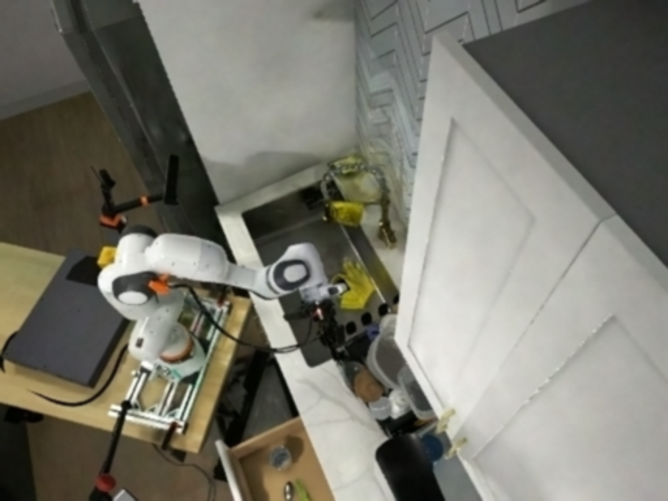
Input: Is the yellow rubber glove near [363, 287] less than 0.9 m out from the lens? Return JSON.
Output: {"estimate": false}
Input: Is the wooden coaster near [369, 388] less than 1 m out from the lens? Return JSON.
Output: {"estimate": false}
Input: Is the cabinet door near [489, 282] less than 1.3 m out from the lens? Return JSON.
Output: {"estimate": true}
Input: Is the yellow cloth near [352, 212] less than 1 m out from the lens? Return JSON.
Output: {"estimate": false}
